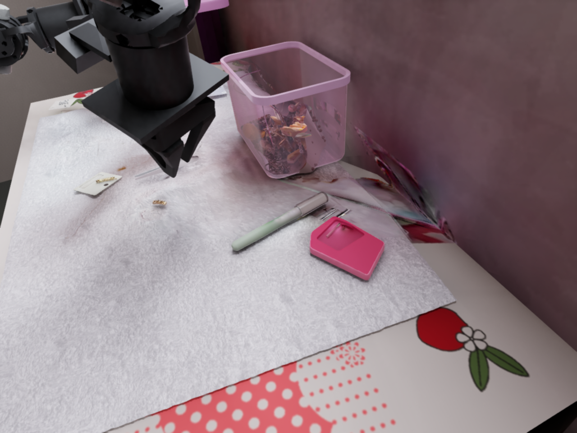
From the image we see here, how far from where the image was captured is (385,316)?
30.7 cm

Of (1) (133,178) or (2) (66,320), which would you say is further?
(1) (133,178)

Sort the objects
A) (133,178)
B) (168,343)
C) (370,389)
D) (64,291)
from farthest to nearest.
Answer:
(133,178) → (64,291) → (168,343) → (370,389)

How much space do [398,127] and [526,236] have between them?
16.6cm

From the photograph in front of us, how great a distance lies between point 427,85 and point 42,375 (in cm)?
39.3

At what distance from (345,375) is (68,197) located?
41.1 centimetres

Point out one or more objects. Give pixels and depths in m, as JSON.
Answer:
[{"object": "translucent pink plastic box", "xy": [301, 115], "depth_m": 0.425}, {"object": "pink plastic case", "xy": [354, 251], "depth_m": 0.353}, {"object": "white earring card", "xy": [90, 186], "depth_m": 0.498}, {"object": "green tube", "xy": [240, 241], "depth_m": 0.376}]

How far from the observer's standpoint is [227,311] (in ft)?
1.072

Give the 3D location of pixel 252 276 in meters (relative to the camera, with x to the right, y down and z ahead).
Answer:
(-0.033, 0.056, 0.354)

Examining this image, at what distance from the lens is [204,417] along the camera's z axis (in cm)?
26.4

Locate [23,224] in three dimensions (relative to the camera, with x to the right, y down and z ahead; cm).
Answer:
(-31.3, 0.9, 45.3)

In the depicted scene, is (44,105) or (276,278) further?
(44,105)

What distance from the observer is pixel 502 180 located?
28.8cm

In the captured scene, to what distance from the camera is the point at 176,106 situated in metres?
0.308

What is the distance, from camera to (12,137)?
1.924 meters

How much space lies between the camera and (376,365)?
280 mm

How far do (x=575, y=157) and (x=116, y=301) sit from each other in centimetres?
36.6

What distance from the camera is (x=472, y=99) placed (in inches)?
11.45
